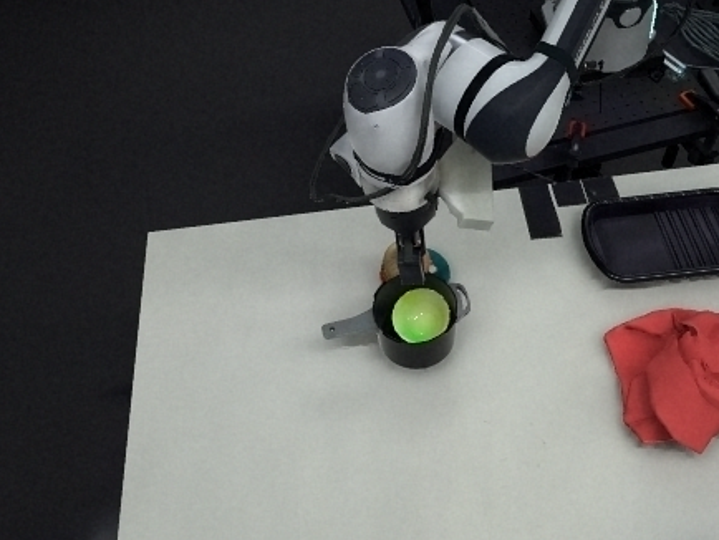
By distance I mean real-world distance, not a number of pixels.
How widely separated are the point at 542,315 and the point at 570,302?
48mm

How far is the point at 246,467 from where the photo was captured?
1029 millimetres

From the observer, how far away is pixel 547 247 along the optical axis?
1.191 m

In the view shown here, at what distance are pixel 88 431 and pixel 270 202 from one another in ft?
2.695

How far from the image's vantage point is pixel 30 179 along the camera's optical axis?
2453 mm

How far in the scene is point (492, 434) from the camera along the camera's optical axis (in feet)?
3.378

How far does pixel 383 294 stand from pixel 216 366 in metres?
0.263

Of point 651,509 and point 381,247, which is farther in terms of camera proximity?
point 381,247

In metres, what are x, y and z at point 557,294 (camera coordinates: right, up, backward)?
(0.289, -0.034, -1.143)

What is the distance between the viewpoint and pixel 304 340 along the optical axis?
44.53 inches

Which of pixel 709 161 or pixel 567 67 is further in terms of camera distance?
pixel 709 161

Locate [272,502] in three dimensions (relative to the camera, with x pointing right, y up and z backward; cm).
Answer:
(-11.1, -29.5, -100.0)

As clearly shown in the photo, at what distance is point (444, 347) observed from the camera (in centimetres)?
105.6

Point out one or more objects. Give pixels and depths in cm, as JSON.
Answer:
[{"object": "black pot", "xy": [393, 348], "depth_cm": 105.0}]

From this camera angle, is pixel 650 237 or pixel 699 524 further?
pixel 650 237

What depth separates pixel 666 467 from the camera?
989mm

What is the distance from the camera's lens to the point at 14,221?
7.736 feet

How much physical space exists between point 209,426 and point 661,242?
2.347ft
